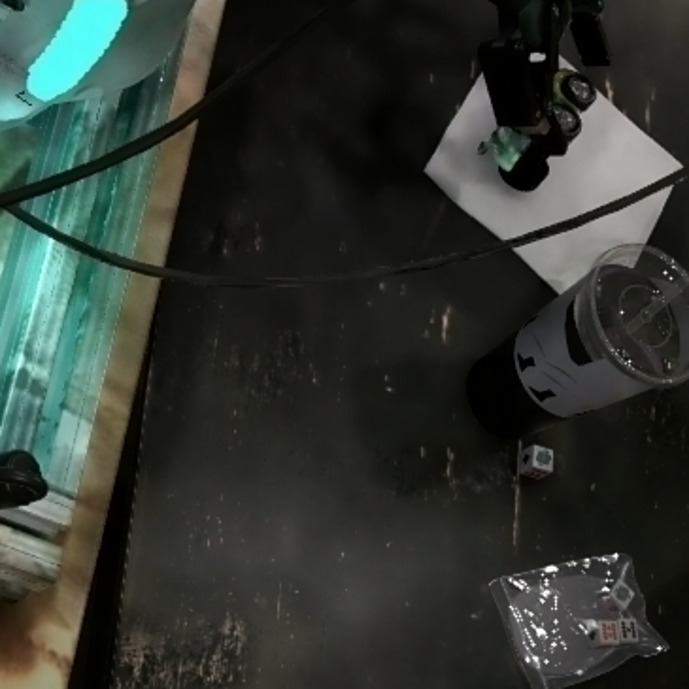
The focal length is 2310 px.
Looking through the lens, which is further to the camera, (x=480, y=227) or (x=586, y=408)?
(x=480, y=227)

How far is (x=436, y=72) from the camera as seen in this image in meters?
1.56

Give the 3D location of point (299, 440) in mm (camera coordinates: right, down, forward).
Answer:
(-27, 58, 1401)

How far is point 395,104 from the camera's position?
1.53 meters

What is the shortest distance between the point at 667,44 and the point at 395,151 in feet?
0.93

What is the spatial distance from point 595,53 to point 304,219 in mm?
241

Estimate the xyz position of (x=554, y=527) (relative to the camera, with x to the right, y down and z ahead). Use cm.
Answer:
(13.5, 11.8, 148.3)

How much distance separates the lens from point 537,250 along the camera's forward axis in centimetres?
155.4

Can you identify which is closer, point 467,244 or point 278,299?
point 278,299

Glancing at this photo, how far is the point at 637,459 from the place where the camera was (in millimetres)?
1541

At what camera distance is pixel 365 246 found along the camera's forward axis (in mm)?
1480

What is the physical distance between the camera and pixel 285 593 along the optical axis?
135.8 centimetres

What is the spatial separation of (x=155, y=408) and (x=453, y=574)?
0.720 feet

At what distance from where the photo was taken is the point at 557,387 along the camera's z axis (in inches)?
55.27

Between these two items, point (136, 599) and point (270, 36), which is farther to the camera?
point (270, 36)

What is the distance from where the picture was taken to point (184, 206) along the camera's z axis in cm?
141.5

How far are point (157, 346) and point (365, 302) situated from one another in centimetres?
15.8
